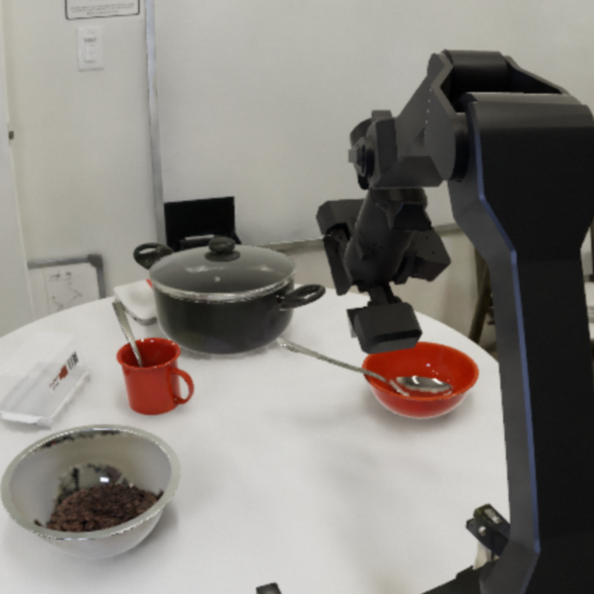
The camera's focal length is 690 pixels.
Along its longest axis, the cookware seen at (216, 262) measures 248 mm.
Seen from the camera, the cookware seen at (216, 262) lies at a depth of 1106 mm.
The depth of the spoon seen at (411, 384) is 987 mm.
